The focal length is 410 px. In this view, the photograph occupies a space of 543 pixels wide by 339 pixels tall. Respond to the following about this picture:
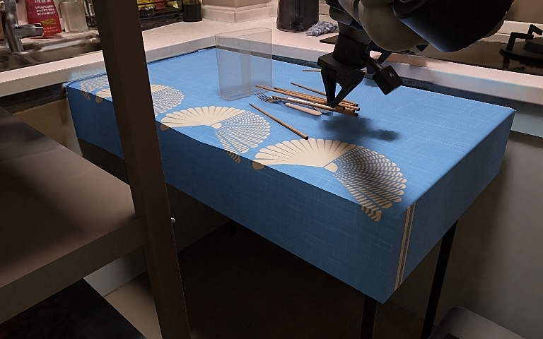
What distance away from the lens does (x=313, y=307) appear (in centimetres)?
140.6

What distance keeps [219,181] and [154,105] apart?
0.283m

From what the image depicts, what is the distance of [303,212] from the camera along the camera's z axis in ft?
2.230

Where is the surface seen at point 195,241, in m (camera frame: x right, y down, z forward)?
(-0.317, 0.302, 1.731)

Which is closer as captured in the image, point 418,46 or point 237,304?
point 418,46

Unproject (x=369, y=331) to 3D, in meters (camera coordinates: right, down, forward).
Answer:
(0.188, 0.311, 0.795)

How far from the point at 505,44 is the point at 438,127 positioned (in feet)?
1.776

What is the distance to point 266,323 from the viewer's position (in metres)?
1.350

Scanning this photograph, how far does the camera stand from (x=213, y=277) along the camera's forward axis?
1.541 m

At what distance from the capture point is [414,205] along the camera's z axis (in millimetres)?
595

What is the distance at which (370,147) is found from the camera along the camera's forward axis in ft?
2.445

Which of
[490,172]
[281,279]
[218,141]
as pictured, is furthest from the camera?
[281,279]

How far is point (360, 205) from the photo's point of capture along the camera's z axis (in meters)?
0.595

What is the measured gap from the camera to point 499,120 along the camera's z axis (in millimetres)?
846

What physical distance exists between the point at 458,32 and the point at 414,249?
0.400 metres

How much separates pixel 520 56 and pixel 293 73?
0.585 m

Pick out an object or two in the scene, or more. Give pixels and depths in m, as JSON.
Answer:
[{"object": "pan support", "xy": [534, 46], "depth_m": 1.076}, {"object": "clear utensil holder", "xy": [235, 56], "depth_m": 0.939}, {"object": "brown wooden chopstick", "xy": [298, 97], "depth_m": 0.866}, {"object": "grey cloth", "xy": [323, 29], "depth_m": 1.412}]

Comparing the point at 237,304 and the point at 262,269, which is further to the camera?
the point at 262,269
